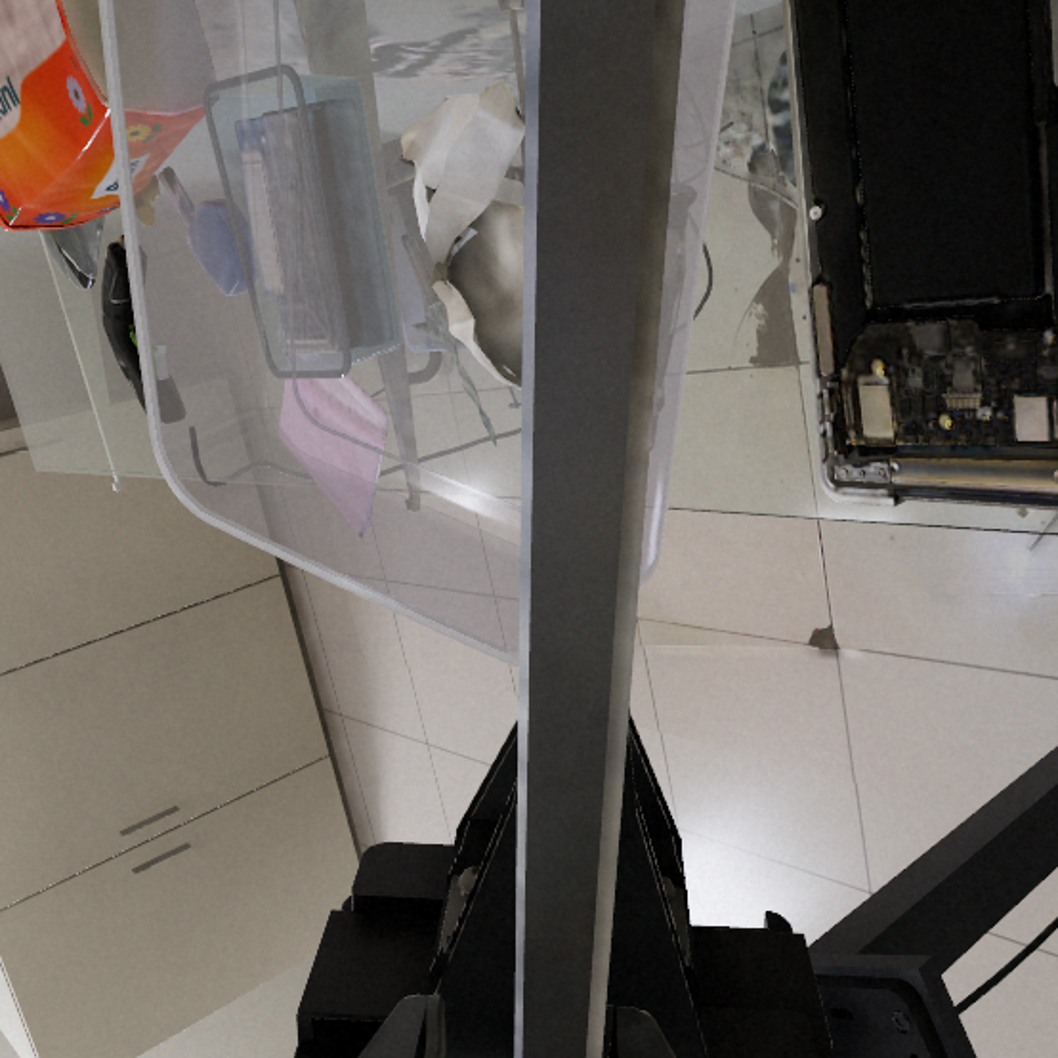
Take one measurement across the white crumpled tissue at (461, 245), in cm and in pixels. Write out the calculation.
Real span ≈ 10.8 cm
Opposite edges: (461, 341), (463, 93)
Apparent span = sqrt((463 - 461)^2 + (341 - 93)^2) = 248 px
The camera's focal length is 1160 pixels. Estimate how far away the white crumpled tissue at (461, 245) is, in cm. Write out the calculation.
Distance from the camera = focal length * real span / apparent span = 1160 * 10.8 / 248 = 50.5 cm
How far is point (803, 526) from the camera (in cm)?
161.9
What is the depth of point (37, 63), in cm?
71.2
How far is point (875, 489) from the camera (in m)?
0.44
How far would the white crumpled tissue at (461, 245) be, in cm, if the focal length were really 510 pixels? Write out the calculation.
Distance from the camera = focal length * real span / apparent span = 510 * 10.8 / 248 = 22.2 cm
